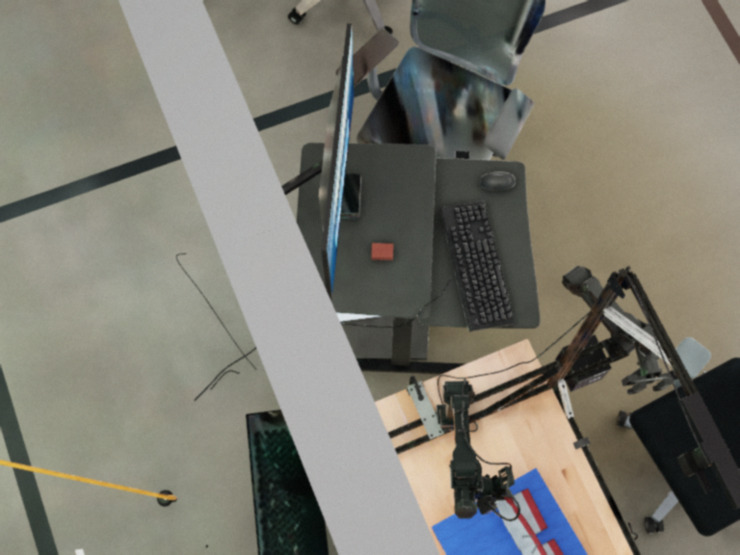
depth of the keyboard seen at (469, 223)
Give it in feet. Round it. Write numbers in words.
Eleven feet
Tell me the distance from the viewpoint to the mouse seen at (495, 184). Give it in feet. Round it. Write numbers in words.
Eleven feet
What distance separates point (641, 519) from the camera? Give it in feet. Round it. Write numbers in words.
Thirteen feet
